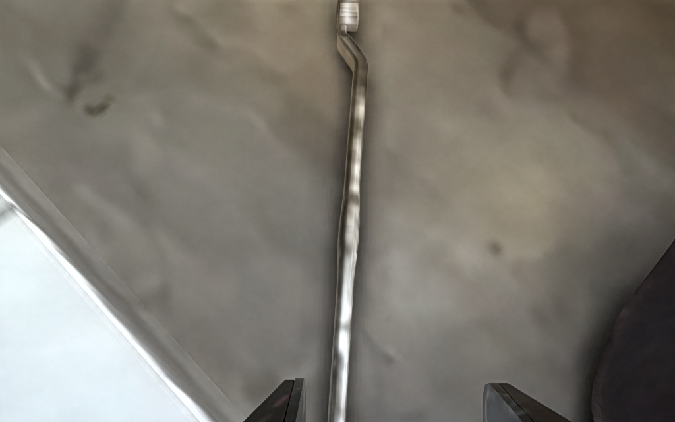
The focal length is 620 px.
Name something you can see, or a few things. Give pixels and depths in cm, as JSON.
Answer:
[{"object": "silver double ring spanner", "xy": [341, 365], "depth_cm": 16.2}]

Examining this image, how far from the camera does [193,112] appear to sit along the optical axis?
19.5 cm

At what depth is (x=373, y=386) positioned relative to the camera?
170 mm

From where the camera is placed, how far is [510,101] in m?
0.21

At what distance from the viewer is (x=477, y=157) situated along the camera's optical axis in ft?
0.65

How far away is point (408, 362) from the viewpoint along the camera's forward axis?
0.569 ft

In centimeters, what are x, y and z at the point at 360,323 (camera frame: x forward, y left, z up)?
(17.6, -0.6, -3.2)

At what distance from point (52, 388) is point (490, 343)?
0.374ft

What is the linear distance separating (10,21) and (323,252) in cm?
12.5

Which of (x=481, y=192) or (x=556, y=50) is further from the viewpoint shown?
(x=556, y=50)

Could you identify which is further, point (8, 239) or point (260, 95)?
point (260, 95)

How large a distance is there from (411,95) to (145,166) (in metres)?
0.09

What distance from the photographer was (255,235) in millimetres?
182

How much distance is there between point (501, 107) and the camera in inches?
8.13

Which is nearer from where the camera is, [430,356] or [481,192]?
[430,356]

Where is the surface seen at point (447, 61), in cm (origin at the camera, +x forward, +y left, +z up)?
(21.1, -3.7, 5.1)

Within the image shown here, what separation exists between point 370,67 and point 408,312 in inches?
3.25

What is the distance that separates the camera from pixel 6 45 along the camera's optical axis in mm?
196
